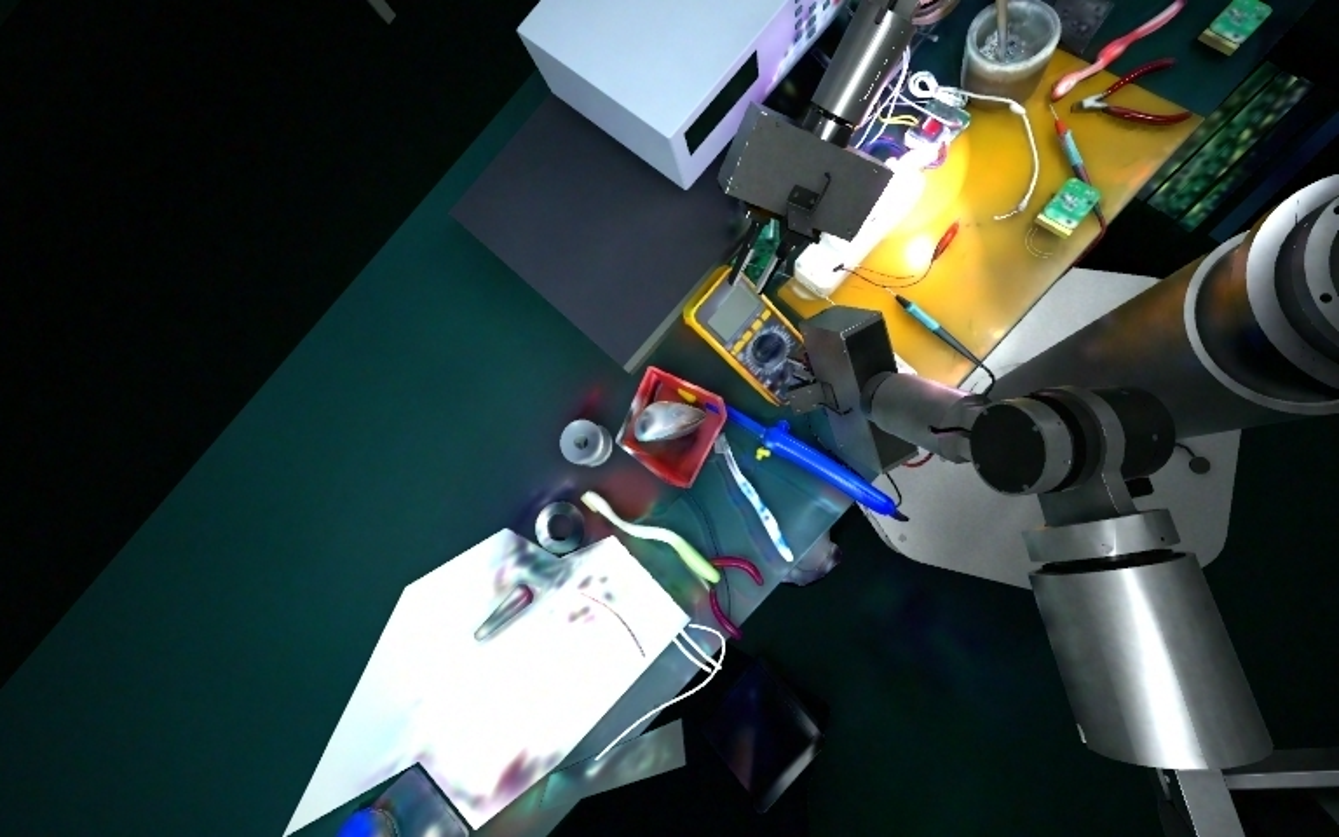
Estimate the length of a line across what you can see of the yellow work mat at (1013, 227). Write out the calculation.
Physical size ≈ 20.8 cm
Edge pixels: (943, 162), (1063, 273)
Apparent size = √((1063 − 943)² + (273 − 162)²) = 163 px
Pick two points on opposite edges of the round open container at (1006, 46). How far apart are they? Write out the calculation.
Physical size ≈ 10.2 cm
Edge pixels: (966, 37), (1052, 57)
Apparent size = √((1052 − 966)² + (57 − 37)²) = 88 px
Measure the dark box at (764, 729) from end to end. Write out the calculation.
Physical size ≈ 21.7 cm
Edge pixels: (725, 762), (800, 700)
Apparent size = √((800 − 725)² + (762 − 700)²) = 97 px
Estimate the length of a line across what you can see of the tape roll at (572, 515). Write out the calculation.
Physical size ≈ 6.8 cm
Edge pixels: (560, 502), (560, 552)
Apparent size = 552 − 502 = 50 px
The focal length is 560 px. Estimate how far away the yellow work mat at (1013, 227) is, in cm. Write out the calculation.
Distance = focal length × physical size ÷ apparent size = 560 × 20.8 ÷ 163 = 71.5 cm
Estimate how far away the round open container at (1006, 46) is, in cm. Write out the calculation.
Distance = focal length × physical size ÷ apparent size = 560 × 10.2 ÷ 88 = 64.9 cm
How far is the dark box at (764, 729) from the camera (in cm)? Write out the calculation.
Distance = focal length × physical size ÷ apparent size = 560 × 21.7 ÷ 97 = 125.3 cm
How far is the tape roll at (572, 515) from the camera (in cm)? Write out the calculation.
Distance = focal length × physical size ÷ apparent size = 560 × 6.8 ÷ 50 = 76.2 cm
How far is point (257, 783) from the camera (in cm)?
82.2
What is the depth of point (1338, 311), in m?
0.358
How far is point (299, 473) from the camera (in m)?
0.886
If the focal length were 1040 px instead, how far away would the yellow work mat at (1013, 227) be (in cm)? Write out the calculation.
Distance = focal length × physical size ÷ apparent size = 1040 × 20.8 ÷ 163 = 132.7 cm
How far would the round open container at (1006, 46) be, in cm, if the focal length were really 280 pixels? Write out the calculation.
Distance = focal length × physical size ÷ apparent size = 280 × 10.2 ÷ 88 = 32.5 cm
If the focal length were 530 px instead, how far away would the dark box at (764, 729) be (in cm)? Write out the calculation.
Distance = focal length × physical size ÷ apparent size = 530 × 21.7 ÷ 97 = 118.6 cm
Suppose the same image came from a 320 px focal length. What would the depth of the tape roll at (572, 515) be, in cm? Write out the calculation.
Distance = focal length × physical size ÷ apparent size = 320 × 6.8 ÷ 50 = 43.5 cm
